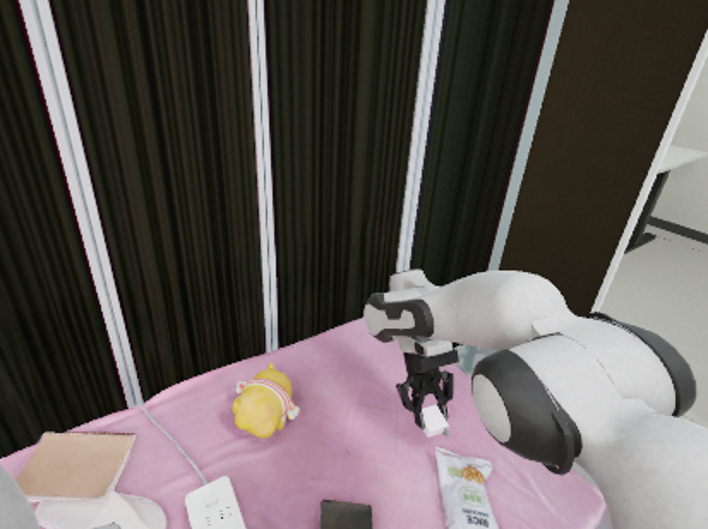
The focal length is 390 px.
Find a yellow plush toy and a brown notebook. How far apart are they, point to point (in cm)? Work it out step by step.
Yellow plush toy: pixel (271, 403), depth ≈ 91.2 cm
Brown notebook: pixel (105, 461), depth ≈ 87.0 cm
Offset in the image plane ≈ 38.2 cm
Depth offset = 91.2 - 87.0 = 4.2 cm
Straight-line distance = √(offset in the image plane² + depth offset²) = √(38.2² + 4.2²) = 38.4 cm
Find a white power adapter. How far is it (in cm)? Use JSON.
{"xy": [436, 423], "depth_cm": 86.6}
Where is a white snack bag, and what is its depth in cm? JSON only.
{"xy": [472, 511], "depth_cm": 75.5}
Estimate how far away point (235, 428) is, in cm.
95.2
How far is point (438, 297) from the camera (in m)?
0.61
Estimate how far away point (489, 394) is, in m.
0.40
